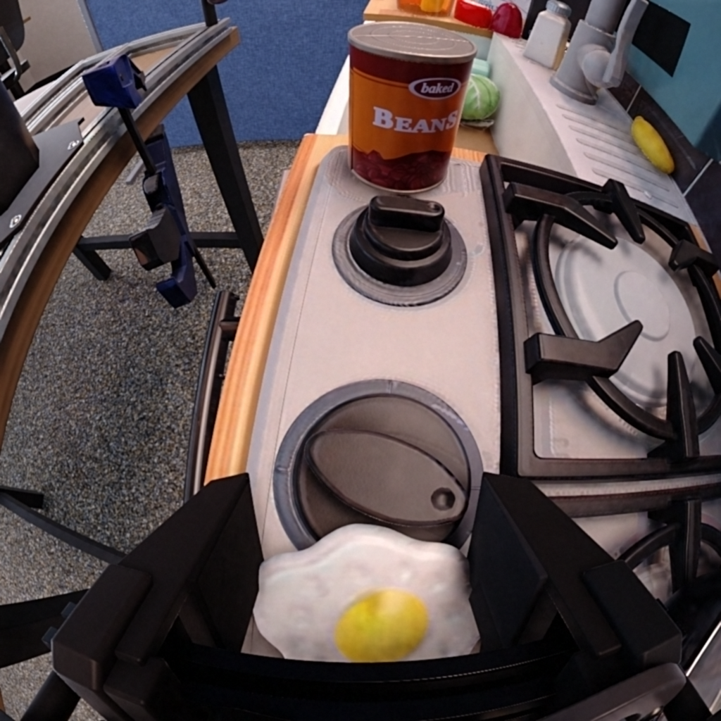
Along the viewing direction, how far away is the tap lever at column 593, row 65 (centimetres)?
16.8
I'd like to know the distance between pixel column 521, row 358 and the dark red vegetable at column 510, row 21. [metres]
0.445
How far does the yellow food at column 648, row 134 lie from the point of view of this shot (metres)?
0.178
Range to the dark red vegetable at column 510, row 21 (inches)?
10.1
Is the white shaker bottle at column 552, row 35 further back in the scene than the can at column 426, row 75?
Yes
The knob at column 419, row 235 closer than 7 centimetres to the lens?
No
